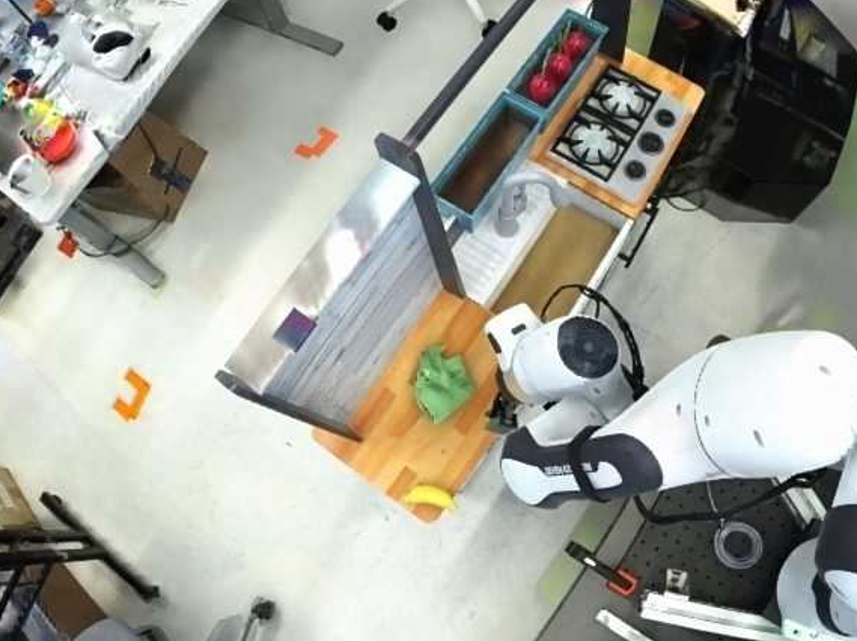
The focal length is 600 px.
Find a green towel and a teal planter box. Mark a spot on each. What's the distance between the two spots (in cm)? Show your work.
Green towel: pixel (439, 391), depth ≈ 106.4 cm
Teal planter box: pixel (506, 116), depth ≈ 114.2 cm
Gap in the image plane ≈ 54.6 cm
Depth gap = 114.2 − 106.4 = 7.8 cm
Distance = √(gap in the image plane² + depth gap²) = √(54.6² + 7.8²) = 55.2 cm
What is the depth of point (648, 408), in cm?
45.0
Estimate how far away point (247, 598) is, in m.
1.58
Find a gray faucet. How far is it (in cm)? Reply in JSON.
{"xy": [556, 196], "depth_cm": 101.3}
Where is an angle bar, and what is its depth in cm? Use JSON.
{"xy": [607, 619], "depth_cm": 78.1}
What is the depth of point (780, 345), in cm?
34.2
